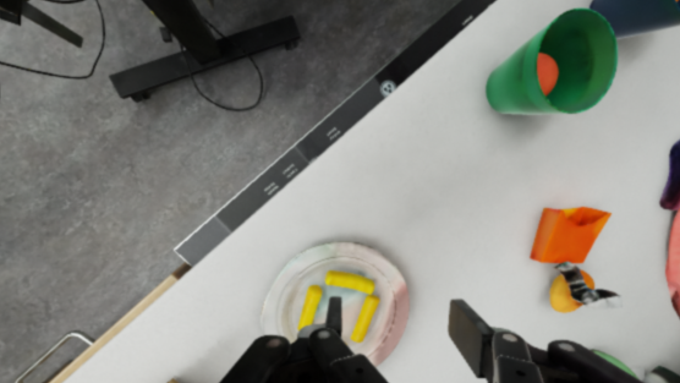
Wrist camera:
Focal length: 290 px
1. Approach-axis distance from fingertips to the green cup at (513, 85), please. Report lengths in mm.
119mm
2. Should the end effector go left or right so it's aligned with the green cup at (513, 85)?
Right
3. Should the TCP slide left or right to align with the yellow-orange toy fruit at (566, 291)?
Right
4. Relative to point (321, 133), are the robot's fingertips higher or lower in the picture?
Lower
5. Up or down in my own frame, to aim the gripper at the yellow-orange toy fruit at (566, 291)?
Down
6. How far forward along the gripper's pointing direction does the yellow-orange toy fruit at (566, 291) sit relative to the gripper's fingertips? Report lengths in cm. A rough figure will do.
16cm
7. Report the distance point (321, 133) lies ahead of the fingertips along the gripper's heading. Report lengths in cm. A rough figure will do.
20cm
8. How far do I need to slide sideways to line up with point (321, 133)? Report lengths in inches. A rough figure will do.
Left 2in
